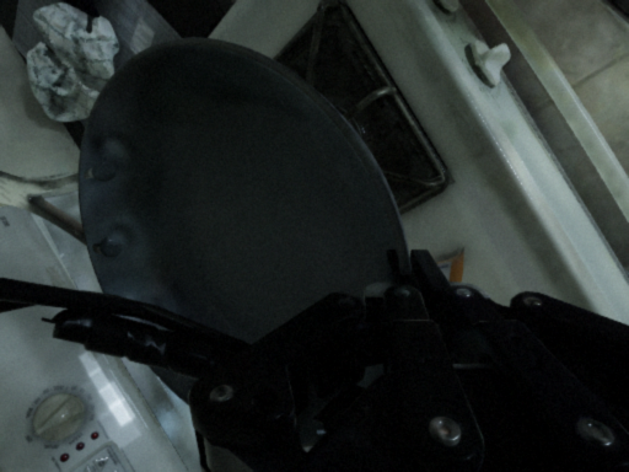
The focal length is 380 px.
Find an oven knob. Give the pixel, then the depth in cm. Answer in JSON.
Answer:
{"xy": [57, 424], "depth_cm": 44.5}

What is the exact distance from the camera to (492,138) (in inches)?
13.39

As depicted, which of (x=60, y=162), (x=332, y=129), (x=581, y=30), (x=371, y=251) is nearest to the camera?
(x=332, y=129)

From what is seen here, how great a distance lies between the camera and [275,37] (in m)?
0.422

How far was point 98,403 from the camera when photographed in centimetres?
49.4

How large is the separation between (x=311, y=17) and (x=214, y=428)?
0.408 meters

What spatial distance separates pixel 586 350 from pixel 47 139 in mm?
1056

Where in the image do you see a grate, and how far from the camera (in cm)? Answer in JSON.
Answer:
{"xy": [324, 5], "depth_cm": 35.5}

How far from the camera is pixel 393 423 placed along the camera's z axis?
78mm

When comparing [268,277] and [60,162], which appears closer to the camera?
[268,277]

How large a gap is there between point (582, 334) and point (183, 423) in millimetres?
623

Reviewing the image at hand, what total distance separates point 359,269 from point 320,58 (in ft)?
1.024

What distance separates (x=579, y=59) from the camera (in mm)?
1008

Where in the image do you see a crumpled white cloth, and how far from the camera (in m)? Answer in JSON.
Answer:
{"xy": [74, 89], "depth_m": 0.780}

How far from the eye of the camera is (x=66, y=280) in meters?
0.523

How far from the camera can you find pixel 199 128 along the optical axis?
218 millimetres

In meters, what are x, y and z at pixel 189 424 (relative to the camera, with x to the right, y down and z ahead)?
(-0.194, 0.294, 0.599)

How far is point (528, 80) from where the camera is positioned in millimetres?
1072

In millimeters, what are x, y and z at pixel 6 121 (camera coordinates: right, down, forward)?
(-661, -247, 826)

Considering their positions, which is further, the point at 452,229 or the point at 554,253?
the point at 452,229

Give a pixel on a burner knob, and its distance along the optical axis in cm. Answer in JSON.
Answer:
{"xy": [477, 52], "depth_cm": 36.9}
